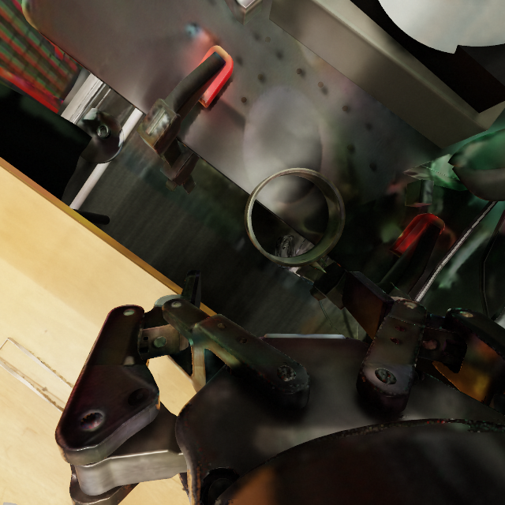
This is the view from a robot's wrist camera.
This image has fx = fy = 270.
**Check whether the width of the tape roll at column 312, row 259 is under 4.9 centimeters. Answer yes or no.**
no

